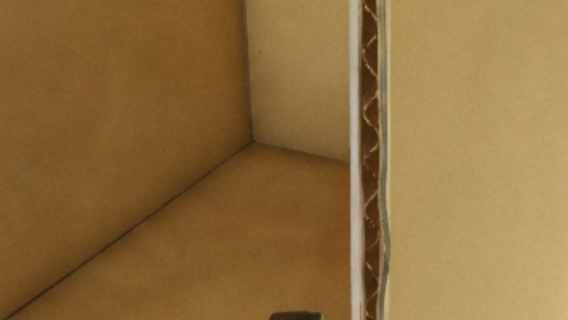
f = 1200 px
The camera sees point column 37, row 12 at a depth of forty-six centimetres.
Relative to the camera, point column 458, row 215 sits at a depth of thirty centimetres.
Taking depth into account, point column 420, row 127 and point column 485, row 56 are four centimetres apart.
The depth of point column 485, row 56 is twenty-nine centimetres.
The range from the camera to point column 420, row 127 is twenty-seven centimetres.
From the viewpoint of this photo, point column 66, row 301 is forty-eight centimetres away.
